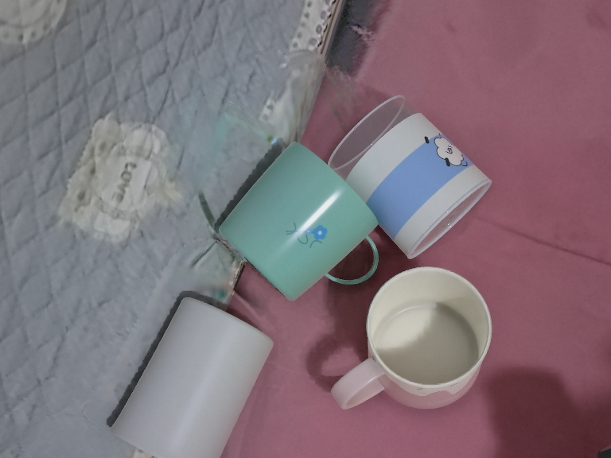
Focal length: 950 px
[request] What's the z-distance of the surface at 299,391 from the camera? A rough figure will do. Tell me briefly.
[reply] That's 71 cm.
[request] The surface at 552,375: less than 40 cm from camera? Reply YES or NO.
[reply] NO
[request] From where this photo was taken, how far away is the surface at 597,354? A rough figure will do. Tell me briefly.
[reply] 71 cm, roughly.
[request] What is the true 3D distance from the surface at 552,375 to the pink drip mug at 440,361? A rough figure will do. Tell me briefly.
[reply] 8 cm
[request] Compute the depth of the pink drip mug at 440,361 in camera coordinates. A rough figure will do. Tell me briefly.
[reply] That's 70 cm.
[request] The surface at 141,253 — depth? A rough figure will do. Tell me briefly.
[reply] That's 70 cm.
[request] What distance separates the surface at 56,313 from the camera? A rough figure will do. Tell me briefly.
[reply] Roughly 66 cm from the viewpoint.
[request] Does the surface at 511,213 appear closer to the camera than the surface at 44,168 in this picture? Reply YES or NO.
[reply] NO
